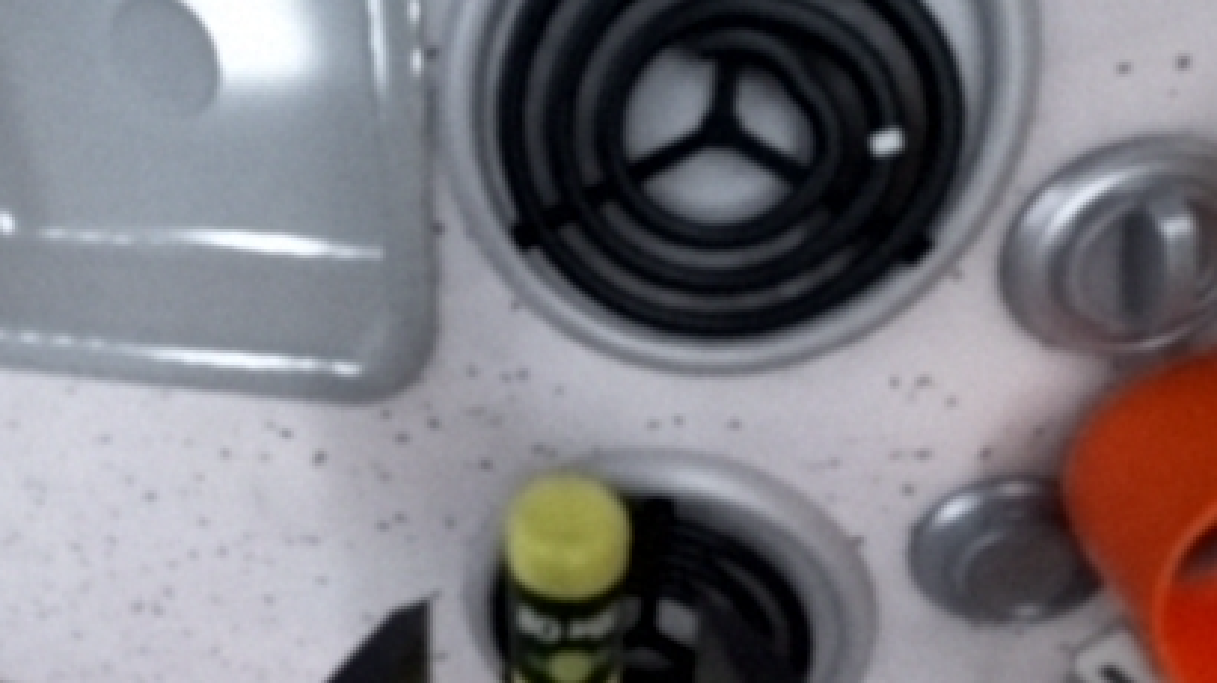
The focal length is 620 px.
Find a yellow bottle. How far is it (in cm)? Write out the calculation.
Location: (562, 574)
Edges: (511, 629), (623, 629)
Apparent size = 623 − 511 = 112 px
Actual size ≈ 3.0 cm
Distance from the camera = focal length × actual size ÷ apparent size = 620 × 3.0 ÷ 112 = 16.6 cm
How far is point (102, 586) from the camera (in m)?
0.254
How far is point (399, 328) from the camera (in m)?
0.184
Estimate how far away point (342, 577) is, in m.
0.232
